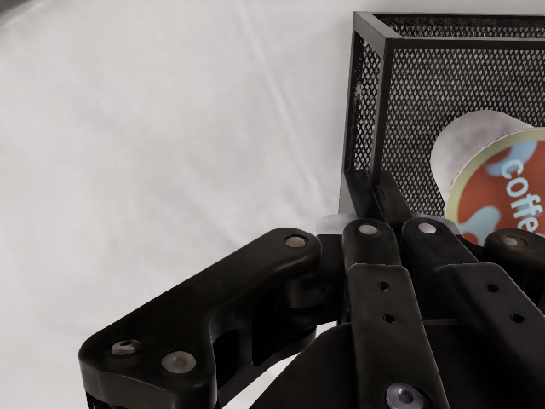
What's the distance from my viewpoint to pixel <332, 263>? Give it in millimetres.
about 123 millimetres
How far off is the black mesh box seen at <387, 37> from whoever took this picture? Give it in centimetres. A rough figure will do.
about 14 centimetres
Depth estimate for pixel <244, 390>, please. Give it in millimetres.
about 273 millimetres
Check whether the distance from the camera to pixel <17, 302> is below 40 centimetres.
yes
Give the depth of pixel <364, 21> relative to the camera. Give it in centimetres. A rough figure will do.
about 17 centimetres
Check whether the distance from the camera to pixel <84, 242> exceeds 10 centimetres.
yes
